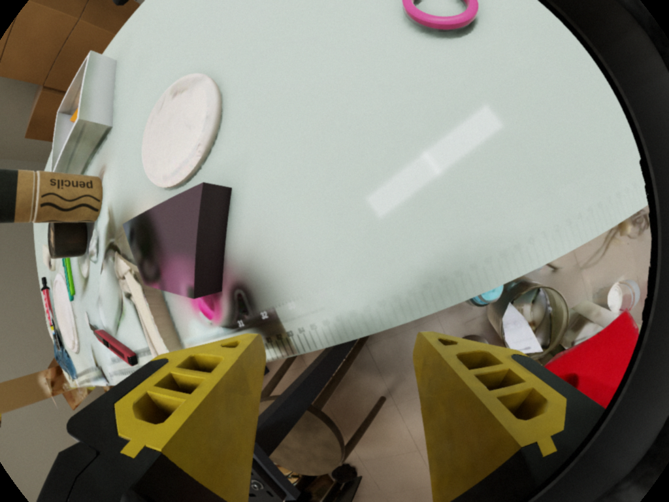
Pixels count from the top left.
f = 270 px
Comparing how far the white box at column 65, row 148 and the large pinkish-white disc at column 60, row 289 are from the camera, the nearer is the white box.
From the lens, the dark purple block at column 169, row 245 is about 181 mm away.
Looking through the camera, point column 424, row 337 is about 84 mm away.
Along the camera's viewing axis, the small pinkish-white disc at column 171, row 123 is 199 mm out.
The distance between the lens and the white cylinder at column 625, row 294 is 514 mm.
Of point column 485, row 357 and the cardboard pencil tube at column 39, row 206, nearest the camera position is point column 485, row 357.
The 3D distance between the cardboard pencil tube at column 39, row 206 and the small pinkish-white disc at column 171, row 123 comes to 219 mm.
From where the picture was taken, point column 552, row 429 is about 31 mm away.
